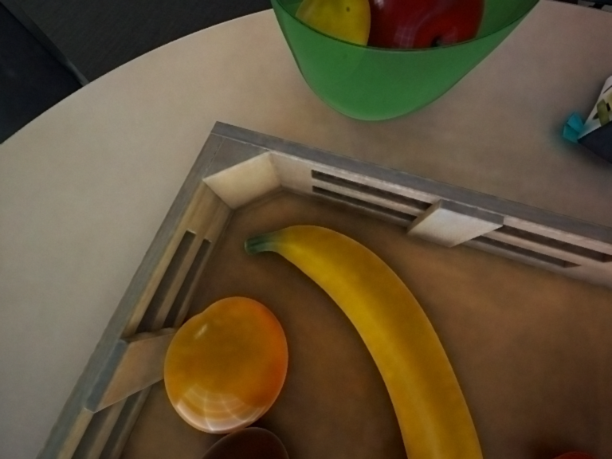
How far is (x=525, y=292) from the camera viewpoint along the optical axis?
15.1 cm

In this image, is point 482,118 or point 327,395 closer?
point 327,395

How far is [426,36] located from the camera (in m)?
0.145

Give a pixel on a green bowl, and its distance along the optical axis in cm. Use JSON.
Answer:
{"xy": [339, 77], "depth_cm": 13.5}

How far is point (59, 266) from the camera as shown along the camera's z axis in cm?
18.1

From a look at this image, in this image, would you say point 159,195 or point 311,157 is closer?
point 311,157

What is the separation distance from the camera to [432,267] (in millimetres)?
159

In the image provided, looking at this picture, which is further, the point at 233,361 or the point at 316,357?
the point at 316,357

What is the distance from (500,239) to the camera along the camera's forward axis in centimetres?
13.8

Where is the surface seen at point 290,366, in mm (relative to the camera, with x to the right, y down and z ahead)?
(-10, 85, 147)

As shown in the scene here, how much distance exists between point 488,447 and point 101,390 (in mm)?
198

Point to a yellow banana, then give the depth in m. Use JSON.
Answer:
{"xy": [415, 390], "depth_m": 0.108}

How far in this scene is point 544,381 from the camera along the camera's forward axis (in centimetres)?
13.7

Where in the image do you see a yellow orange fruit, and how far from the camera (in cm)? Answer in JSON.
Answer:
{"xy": [239, 336], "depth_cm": 10.4}

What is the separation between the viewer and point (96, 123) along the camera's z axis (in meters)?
0.219

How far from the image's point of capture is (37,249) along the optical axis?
18.7cm

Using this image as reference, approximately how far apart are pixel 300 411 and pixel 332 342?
0.043 metres

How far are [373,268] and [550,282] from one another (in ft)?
0.404

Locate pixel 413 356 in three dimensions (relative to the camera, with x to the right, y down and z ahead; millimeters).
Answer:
(49, 59, 110)

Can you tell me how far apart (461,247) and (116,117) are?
30.8 cm
